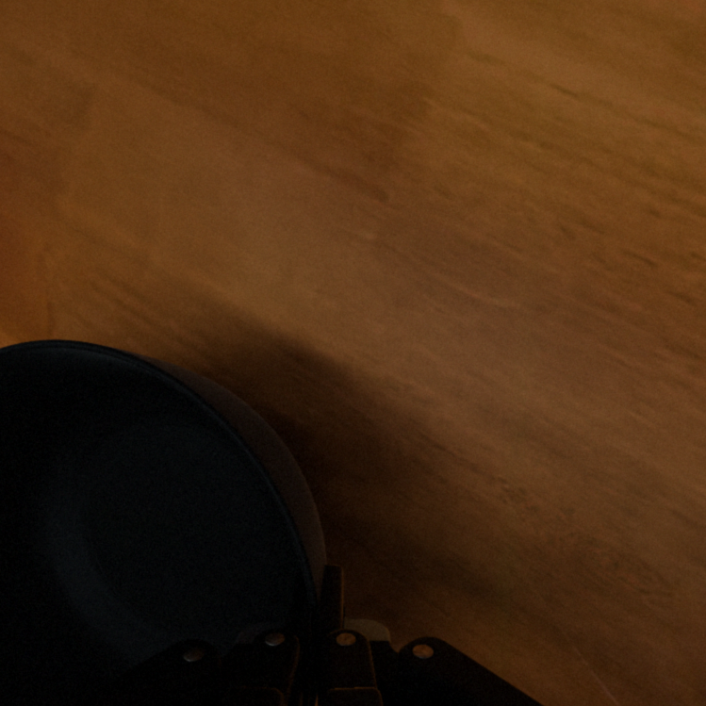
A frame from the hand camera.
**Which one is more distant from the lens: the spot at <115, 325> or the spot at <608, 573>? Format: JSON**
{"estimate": "spot at <115, 325>"}

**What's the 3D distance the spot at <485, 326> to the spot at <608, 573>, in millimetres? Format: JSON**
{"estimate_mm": 108}

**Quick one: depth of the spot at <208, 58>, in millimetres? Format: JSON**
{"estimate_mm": 238}

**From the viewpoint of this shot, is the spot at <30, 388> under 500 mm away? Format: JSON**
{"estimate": true}

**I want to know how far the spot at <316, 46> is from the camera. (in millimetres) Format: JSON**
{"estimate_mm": 226}

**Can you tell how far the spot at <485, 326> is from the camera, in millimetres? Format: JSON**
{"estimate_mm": 220}

